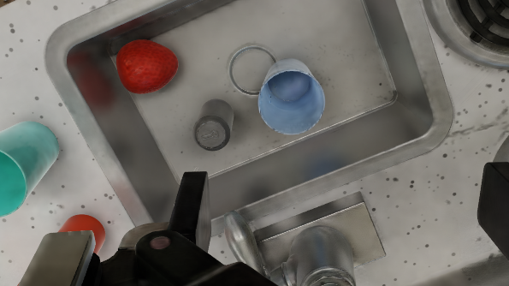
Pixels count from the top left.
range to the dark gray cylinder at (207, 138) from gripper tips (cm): 22.3
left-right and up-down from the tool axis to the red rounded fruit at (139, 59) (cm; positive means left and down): 11.4, 1.7
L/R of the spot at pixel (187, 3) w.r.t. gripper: left
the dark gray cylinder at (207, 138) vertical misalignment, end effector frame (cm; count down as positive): 7.2
